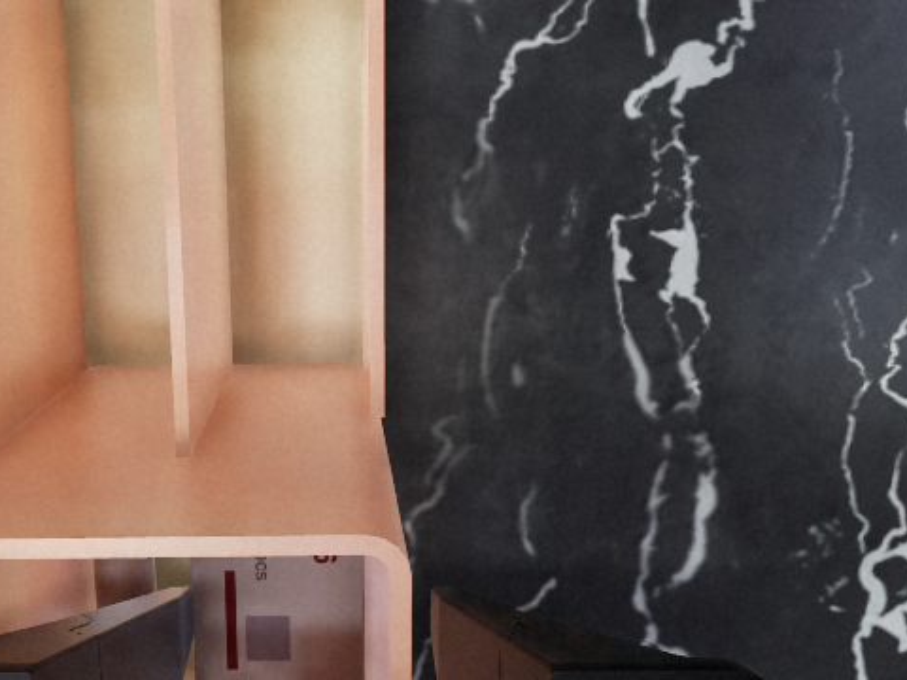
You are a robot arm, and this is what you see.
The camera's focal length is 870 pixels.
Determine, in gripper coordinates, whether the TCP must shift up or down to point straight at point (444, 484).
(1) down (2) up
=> (2) up
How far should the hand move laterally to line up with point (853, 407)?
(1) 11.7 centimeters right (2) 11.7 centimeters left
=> (1) 11.7 centimeters right
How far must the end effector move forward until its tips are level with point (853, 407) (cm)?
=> 1.6 centimeters
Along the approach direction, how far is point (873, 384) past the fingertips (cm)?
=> 1.6 centimeters
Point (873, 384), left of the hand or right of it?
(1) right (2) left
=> (1) right
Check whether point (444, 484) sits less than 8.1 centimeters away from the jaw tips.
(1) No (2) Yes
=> (2) Yes
